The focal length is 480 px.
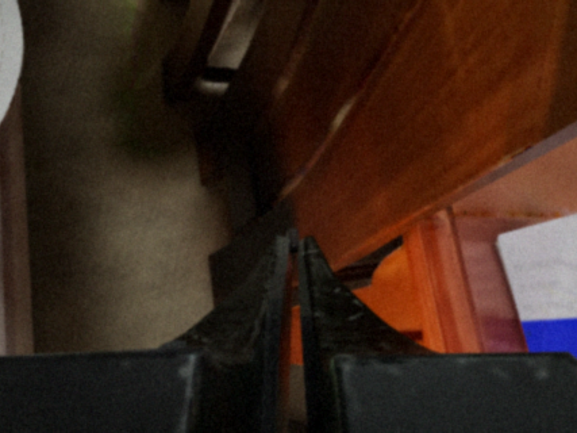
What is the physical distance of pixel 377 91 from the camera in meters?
0.313

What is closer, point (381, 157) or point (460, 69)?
point (460, 69)

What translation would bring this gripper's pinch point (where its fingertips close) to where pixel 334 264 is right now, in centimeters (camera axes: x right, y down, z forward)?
(4.3, 4.1, 31.7)

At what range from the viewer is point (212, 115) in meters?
0.872

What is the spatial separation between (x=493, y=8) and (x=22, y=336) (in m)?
0.636

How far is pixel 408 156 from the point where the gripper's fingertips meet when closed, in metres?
0.157

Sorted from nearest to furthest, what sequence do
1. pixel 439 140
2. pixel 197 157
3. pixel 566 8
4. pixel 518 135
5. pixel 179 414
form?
pixel 179 414
pixel 566 8
pixel 518 135
pixel 439 140
pixel 197 157

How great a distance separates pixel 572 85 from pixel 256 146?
0.544m

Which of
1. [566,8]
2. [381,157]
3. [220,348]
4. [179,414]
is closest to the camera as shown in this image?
[179,414]

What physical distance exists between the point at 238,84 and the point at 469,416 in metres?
0.746

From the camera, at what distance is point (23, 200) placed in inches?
28.51

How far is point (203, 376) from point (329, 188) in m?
0.409

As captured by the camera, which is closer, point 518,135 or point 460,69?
point 518,135

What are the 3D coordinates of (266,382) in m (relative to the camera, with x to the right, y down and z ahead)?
(-0.004, 0.031, 0.089)

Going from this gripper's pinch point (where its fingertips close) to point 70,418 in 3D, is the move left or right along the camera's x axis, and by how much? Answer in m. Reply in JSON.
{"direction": "left", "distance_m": 0.017}

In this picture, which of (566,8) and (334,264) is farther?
(334,264)

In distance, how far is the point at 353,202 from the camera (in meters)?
0.383

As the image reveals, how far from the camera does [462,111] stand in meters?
0.225

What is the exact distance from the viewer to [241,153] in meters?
0.718

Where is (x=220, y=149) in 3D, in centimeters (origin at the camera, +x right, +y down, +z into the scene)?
(-11.8, -11.7, 84.2)

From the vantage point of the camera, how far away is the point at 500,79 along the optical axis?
0.197m

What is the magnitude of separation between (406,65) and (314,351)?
0.224m

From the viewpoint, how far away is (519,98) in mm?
187

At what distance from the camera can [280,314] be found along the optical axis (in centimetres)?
9.5

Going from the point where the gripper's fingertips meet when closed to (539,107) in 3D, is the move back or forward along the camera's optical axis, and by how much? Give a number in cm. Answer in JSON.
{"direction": "forward", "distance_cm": 3.1}

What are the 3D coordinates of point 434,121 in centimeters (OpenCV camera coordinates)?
(7.7, -5.0, 25.0)

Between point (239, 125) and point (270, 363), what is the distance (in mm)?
681
